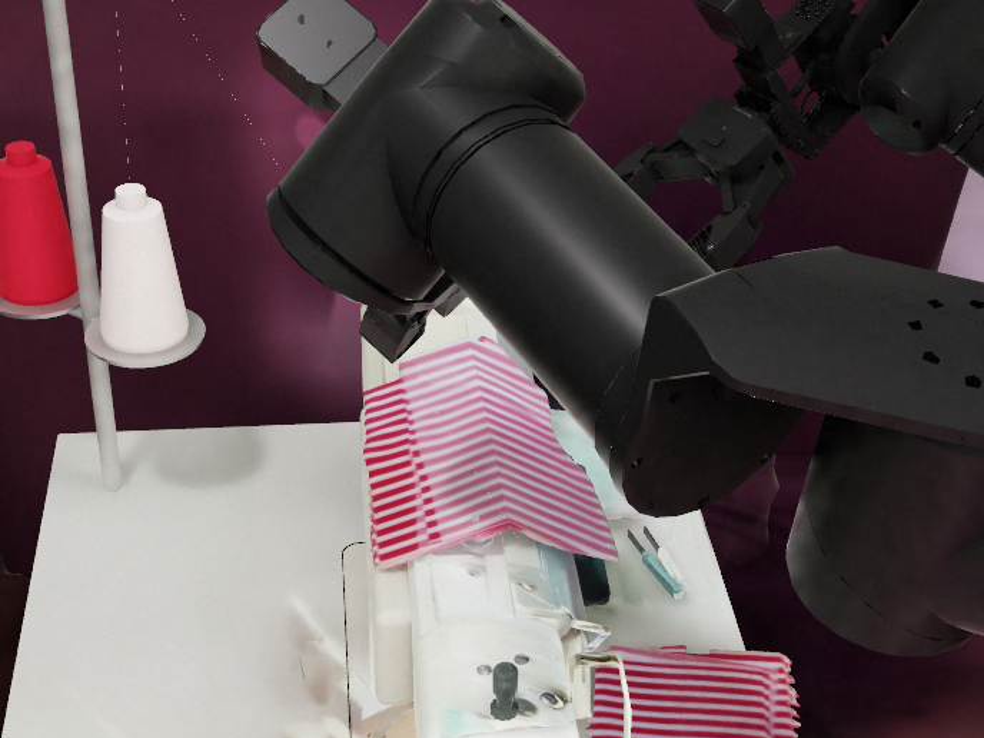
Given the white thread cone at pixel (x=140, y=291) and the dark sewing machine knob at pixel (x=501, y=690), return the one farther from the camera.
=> In this photo, of the white thread cone at pixel (x=140, y=291) and the dark sewing machine knob at pixel (x=501, y=690), the more distant one is the white thread cone.
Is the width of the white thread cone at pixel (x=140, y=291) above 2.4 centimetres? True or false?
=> True.
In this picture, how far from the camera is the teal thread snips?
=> The camera is separated from the teal thread snips by 145 centimetres.
